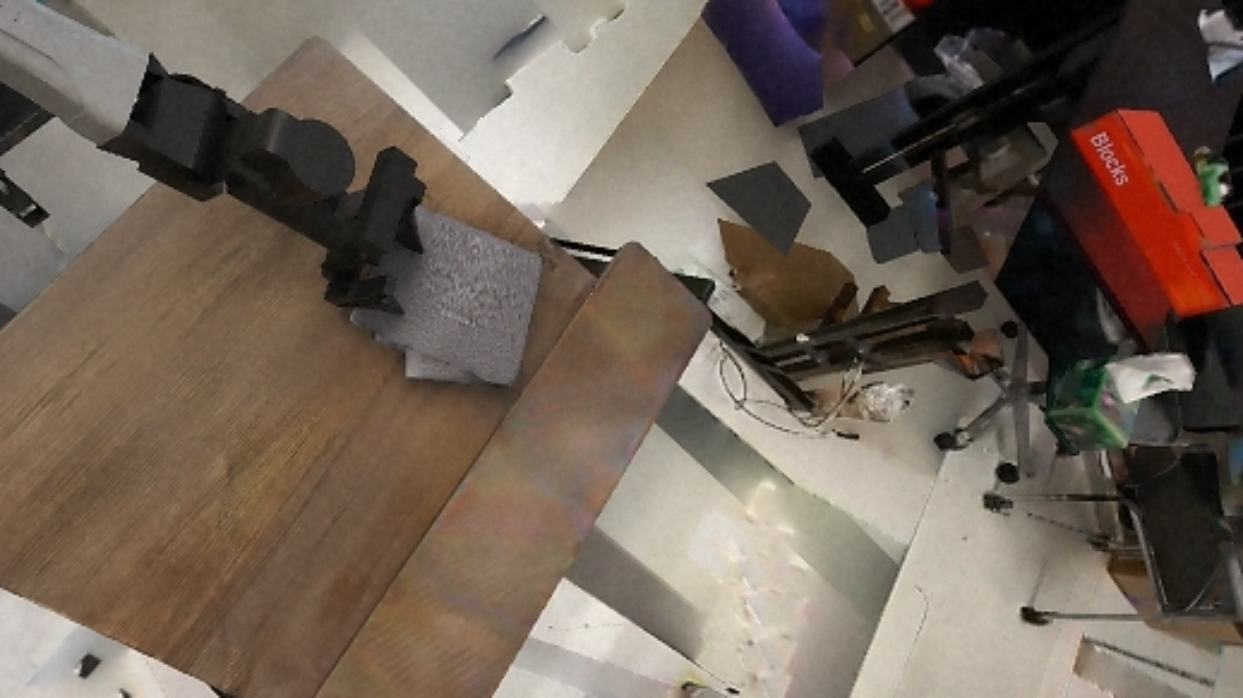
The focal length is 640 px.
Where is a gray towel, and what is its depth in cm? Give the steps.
Position in the image: (459, 298)
Edges: (420, 378), (479, 230)
Apparent size = sqrt((479 - 420)^2 + (378 - 230)^2) = 159 px
Physical size ≈ 19.4 cm
Depth = focal length * physical size / apparent size = 640 * 19.4 / 159 = 78.1 cm
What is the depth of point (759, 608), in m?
1.828
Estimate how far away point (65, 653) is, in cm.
112.2
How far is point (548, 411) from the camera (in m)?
0.681
